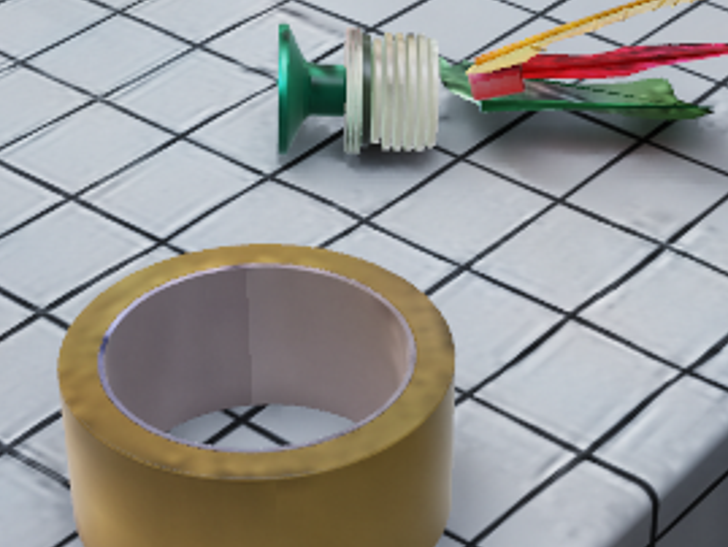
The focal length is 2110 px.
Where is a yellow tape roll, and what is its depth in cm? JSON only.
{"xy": [269, 345], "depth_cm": 55.7}
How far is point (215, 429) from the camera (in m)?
0.560
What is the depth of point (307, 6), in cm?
75.7
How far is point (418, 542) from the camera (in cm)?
51.3
